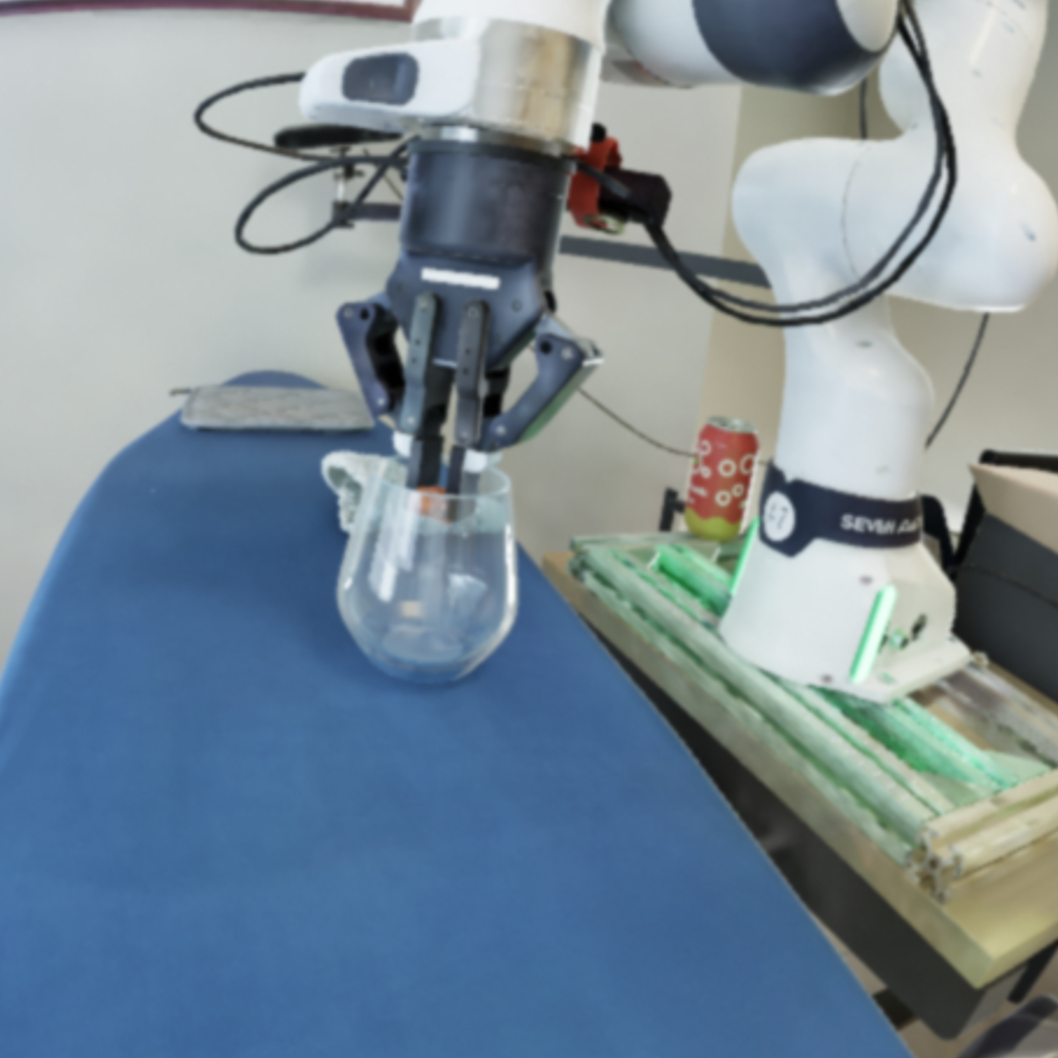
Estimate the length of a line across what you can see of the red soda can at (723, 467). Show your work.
True size ≈ 12.6 cm
Endpoints: (709, 540), (733, 419)
Apparent size = √((733 - 709)² + (540 - 419)²) = 123 px
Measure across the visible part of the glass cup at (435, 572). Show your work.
True size ≈ 8.6 cm
Endpoints: (345, 558), (517, 585)
Apparent size = √((517 - 345)² + (585 - 558)²) = 174 px
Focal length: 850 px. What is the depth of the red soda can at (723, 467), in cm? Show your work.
Depth = focal length · true size / apparent size = 850 · 12.6 / 123 = 87.1 cm
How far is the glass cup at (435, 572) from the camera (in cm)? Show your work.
Depth = focal length · true size / apparent size = 850 · 8.6 / 174 = 42.0 cm
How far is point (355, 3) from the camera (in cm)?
93.2
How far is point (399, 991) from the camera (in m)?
0.26
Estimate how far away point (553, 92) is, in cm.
30.4
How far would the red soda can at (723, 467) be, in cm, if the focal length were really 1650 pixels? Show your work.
Depth = focal length · true size / apparent size = 1650 · 12.6 / 123 = 169.0 cm
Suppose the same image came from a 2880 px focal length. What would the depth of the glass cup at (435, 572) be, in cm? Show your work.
Depth = focal length · true size / apparent size = 2880 · 8.6 / 174 = 142.3 cm
